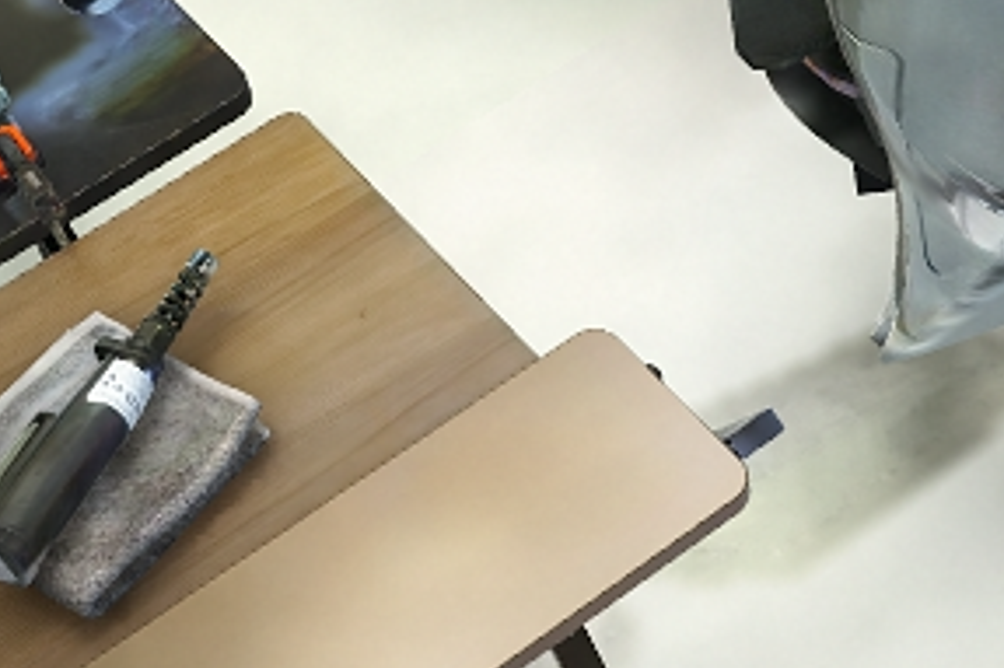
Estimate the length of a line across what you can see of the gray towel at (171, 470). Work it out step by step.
Physical span ≈ 17.2 cm
Opposite edges: (85, 615), (223, 385)
Span in the image = sqrt((223 - 85)^2 + (615 - 385)^2) = 268 px
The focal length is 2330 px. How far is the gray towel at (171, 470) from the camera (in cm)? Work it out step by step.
Depth = focal length * physical span / span in the image = 2330 * 17.2 / 268 = 149.5 cm
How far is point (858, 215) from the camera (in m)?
2.440
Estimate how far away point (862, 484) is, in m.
2.221
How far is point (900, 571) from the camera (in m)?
2.152
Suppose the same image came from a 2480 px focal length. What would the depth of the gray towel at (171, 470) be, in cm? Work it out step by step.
Depth = focal length * physical span / span in the image = 2480 * 17.2 / 268 = 159.2 cm
